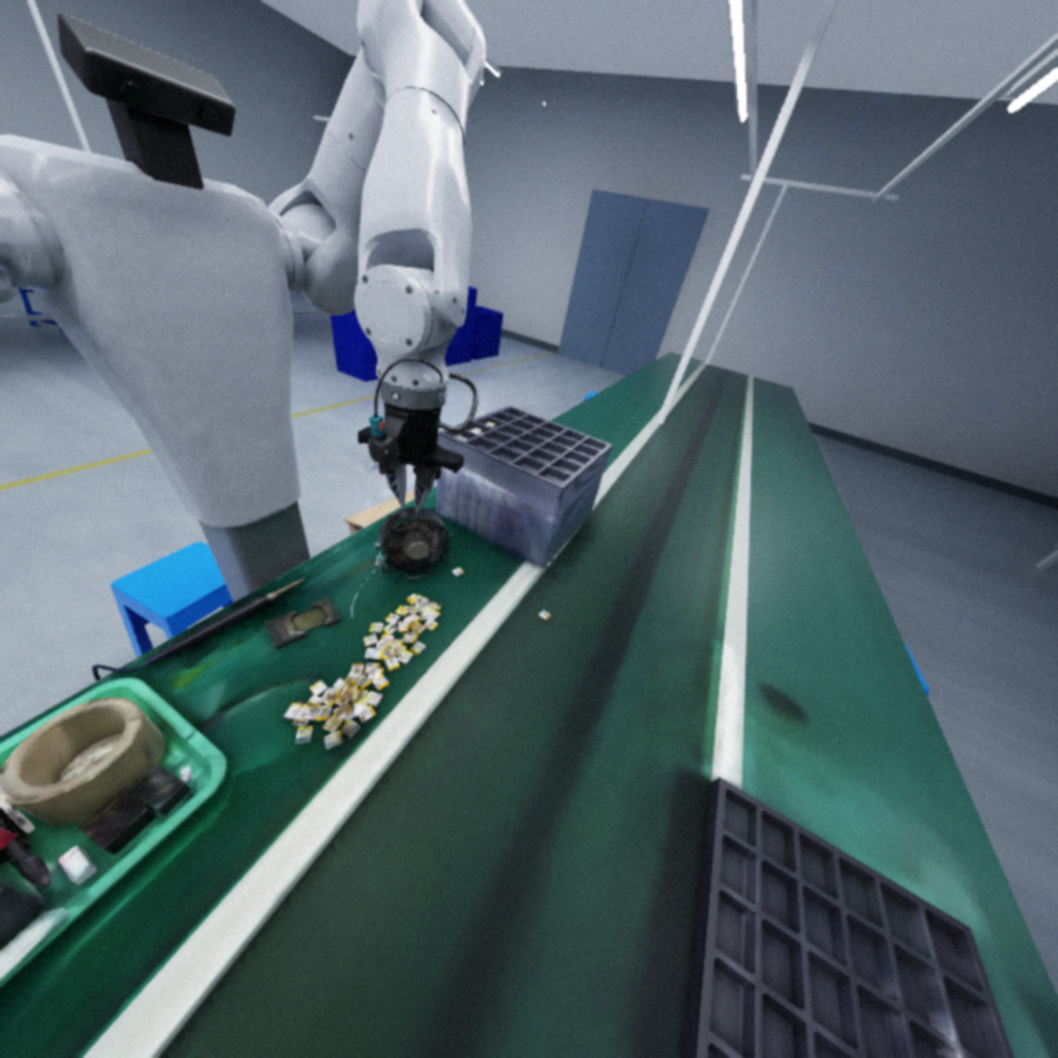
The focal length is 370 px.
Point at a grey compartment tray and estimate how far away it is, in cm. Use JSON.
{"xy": [535, 455], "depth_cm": 79.9}
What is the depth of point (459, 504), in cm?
82.9
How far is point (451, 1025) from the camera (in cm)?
32.3
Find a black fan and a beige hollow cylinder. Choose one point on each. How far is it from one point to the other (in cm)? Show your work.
Black fan: pixel (412, 551), depth ≈ 66.5 cm
Beige hollow cylinder: pixel (33, 763), depth ≈ 36.5 cm
Offset across the image ≈ 33.8 cm
Depth offset = 66.5 − 36.5 = 30.0 cm
Total distance = √(offset across the image² + depth offset²) = √(33.8² + 30.0²) = 45.2 cm
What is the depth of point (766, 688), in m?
0.667
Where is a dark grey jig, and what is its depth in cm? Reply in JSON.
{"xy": [291, 630], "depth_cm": 57.0}
